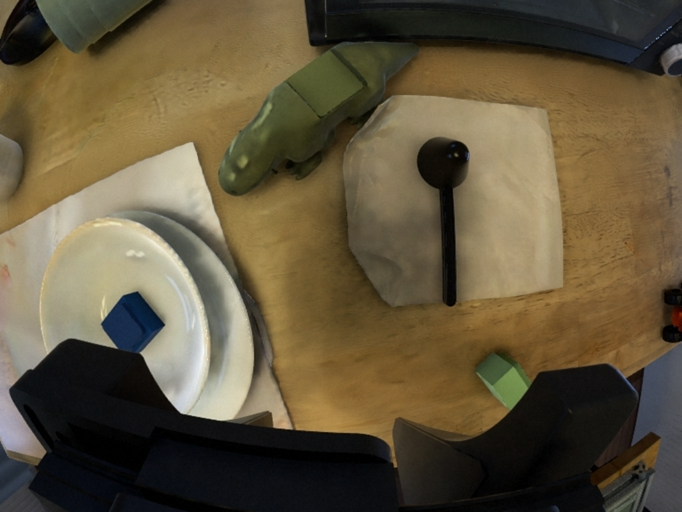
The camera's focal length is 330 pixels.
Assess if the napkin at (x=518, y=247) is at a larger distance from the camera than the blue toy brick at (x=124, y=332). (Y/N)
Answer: Y
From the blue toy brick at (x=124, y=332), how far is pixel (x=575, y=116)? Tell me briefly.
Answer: Estimated: 0.382m.
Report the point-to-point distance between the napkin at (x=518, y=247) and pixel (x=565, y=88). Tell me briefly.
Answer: Approximately 0.152m.
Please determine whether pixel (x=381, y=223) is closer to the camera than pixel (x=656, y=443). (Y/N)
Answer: Y
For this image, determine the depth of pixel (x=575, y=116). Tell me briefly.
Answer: 0.219m.
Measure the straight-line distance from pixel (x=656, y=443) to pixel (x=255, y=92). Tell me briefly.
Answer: Best guess: 0.688m.
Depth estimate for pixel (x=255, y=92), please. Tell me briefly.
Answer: Approximately 0.212m.
